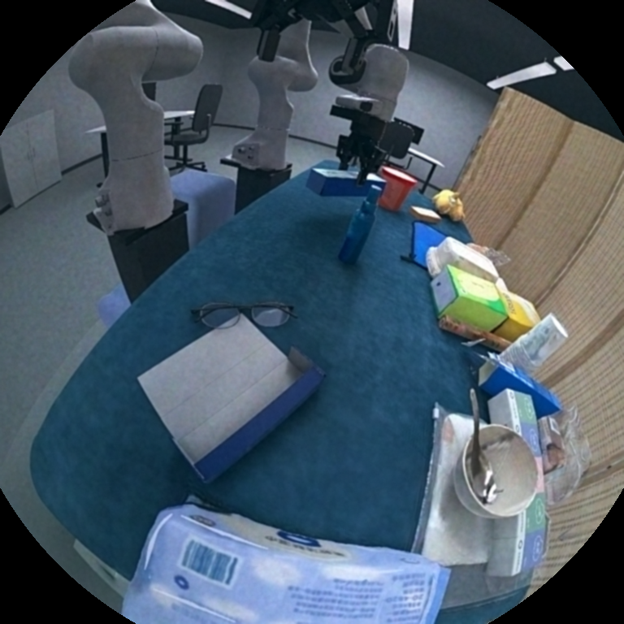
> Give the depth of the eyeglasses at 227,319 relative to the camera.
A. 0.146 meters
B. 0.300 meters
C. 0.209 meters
B. 0.300 meters
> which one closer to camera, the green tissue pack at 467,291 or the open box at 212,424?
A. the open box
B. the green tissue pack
A. the open box
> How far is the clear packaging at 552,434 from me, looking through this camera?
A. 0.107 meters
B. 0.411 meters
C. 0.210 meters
C. 0.210 meters
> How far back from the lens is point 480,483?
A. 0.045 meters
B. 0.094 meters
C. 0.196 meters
C. 0.196 meters
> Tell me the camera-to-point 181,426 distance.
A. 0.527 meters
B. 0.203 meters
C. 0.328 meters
B. 0.203 meters
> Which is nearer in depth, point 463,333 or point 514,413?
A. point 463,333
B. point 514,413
B. point 514,413
